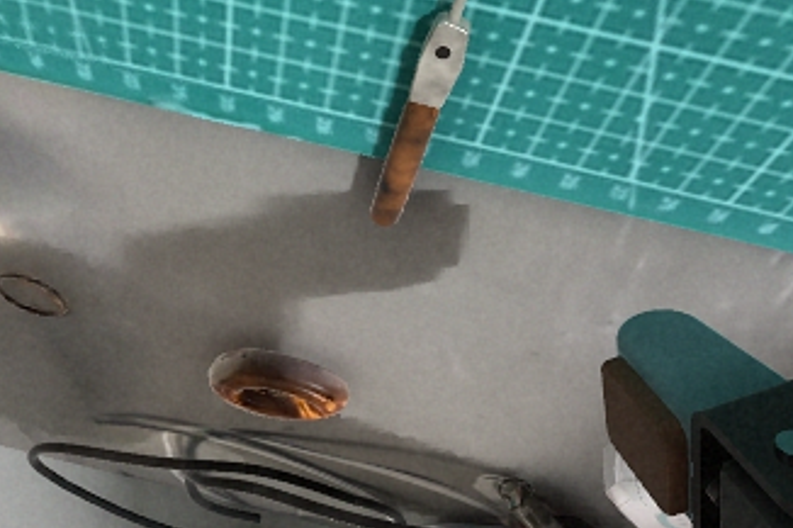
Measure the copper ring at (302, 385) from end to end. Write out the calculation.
Physical size ~ 4.5 cm
Edge pixels: (209, 369), (347, 403)
Size in pixels = sqrt((347 - 209)**2 + (403 - 369)**2) = 142 px
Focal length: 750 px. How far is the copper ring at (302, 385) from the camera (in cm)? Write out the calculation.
Depth = focal length * physical size / size in pixels = 750 * 4.5 / 142 = 23.8 cm
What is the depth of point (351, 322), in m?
0.214
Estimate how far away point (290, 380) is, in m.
0.230
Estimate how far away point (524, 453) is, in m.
0.262
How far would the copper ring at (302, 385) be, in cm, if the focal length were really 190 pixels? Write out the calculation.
Depth = focal length * physical size / size in pixels = 190 * 4.5 / 142 = 6.0 cm
